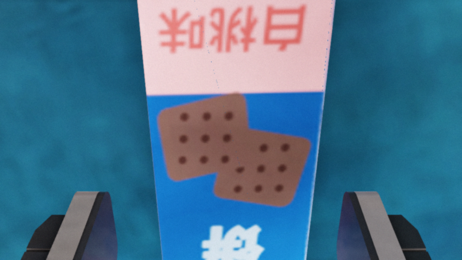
- Figure out the three-component gripper-frame offset to the spot at 429,12. Measure in centimeters. Just the number. Use signs: + is right and up and forward.
= 7.3, 2.1, 9.2
- Could you tell me how far to the left or right the spot at 346,170 is from the fingers? Measure in centimeters. Just the number. Count right as positive.
= 5.1
- What's the distance from the claw tips to the spot at 226,216? Measure in centimeters. Just the number.
= 5.2
- Suppose you drive the end effector forward by 20 cm. Would you still come up short of the spot at 346,170? True or false?
= False.
